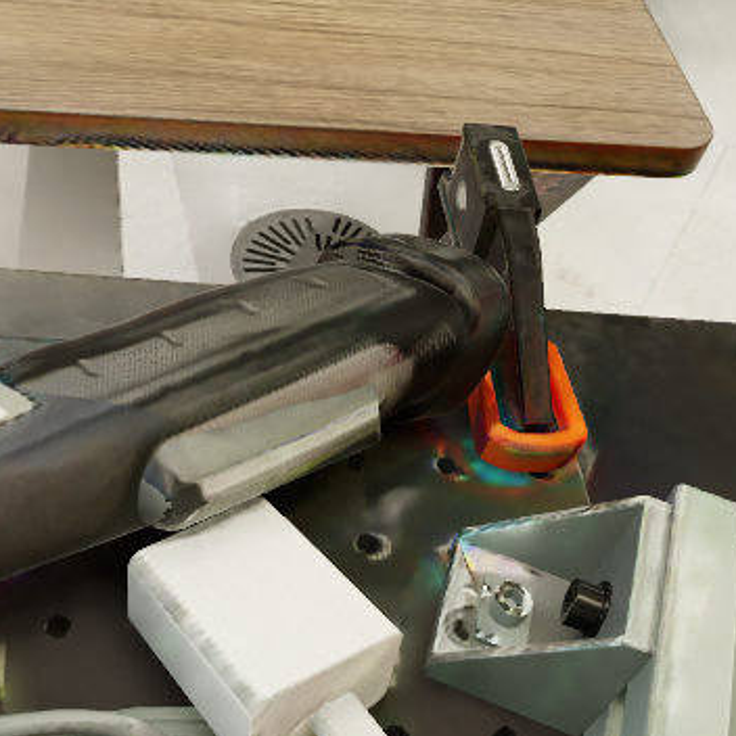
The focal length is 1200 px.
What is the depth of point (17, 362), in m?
0.252
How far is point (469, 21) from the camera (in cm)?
48.1
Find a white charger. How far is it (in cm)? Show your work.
Position in the image: (251, 596)
Edges: (177, 684), (334, 566)
Size in the image = sqrt((334 - 177)^2 + (684 - 566)^2) = 196 px
Real size: about 4.1 cm
Depth = focal length * real size / size in the image = 1200 * 4.1 / 196 = 25.1 cm
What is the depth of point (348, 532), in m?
0.296
